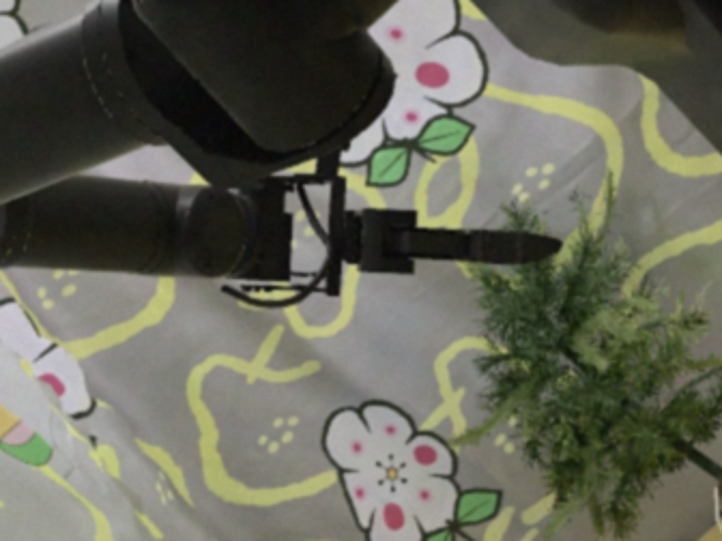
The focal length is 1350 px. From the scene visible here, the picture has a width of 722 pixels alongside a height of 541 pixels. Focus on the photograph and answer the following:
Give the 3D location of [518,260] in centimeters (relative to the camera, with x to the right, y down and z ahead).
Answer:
(13.3, -0.8, 115.5)

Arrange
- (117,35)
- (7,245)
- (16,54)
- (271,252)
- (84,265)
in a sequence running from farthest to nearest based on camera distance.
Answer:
(271,252), (84,265), (7,245), (16,54), (117,35)

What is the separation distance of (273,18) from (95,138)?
134 millimetres

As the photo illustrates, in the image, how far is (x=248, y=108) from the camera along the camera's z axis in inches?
28.32

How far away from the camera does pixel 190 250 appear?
105.5cm

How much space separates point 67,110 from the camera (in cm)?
74.0

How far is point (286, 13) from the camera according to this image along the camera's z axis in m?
0.686

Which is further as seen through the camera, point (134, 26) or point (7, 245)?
point (7, 245)

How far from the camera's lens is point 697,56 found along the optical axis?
2.100 feet

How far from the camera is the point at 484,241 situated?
3.786 feet

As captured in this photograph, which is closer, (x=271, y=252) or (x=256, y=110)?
(x=256, y=110)

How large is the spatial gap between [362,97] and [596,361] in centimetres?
45.8

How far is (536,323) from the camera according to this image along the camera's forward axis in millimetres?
1208

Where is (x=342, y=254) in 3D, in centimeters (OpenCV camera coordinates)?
(-1.6, -1.4, 115.9)

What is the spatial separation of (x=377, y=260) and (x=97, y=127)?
1.439 feet

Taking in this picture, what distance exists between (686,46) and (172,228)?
0.516 metres

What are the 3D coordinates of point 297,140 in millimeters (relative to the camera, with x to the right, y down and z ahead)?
(-35, -70, 734)

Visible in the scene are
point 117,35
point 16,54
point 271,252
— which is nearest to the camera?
point 117,35

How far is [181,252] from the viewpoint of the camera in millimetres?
1060

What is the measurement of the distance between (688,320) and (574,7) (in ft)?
1.903

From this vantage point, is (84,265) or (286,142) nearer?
(286,142)

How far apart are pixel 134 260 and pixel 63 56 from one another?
1.086 ft

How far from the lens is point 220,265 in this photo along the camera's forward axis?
3.541 ft
